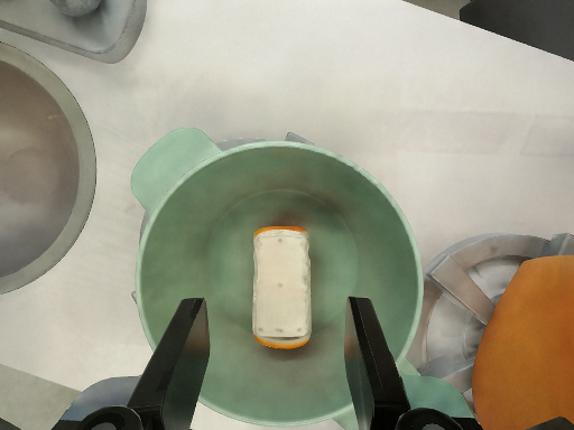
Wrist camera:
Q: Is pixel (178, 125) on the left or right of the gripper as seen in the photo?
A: For pixel (178, 125), it's left.
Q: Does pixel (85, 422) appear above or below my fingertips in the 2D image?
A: Pixel (85, 422) appears below the fingertips in the 2D image.
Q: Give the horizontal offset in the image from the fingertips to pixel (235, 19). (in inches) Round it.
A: Looks like 1 in to the left.
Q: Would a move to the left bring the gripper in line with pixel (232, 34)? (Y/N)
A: Y
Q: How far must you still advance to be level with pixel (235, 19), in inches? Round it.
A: That'd be 6 in.
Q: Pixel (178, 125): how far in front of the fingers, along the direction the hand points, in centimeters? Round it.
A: 14 cm along the approach axis.
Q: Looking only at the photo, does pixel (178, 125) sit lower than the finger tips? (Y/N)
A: N.
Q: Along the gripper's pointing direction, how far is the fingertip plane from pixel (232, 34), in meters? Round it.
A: About 0.16 m.
